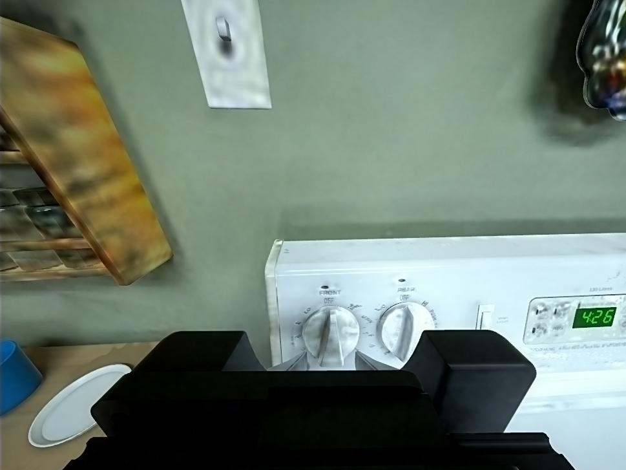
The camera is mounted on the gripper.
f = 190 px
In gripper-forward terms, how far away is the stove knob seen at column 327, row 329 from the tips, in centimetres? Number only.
2.2
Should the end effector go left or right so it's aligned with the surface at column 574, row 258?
right
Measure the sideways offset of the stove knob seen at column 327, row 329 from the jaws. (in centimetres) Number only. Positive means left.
0.3
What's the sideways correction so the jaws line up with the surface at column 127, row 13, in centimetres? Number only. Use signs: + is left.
18.6
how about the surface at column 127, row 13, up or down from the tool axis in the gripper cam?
up
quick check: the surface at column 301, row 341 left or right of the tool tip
left
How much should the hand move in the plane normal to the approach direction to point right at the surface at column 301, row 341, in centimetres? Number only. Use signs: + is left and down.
2.8, 2.3
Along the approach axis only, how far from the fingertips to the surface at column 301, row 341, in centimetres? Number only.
3.4
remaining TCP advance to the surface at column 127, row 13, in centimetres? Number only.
14.2
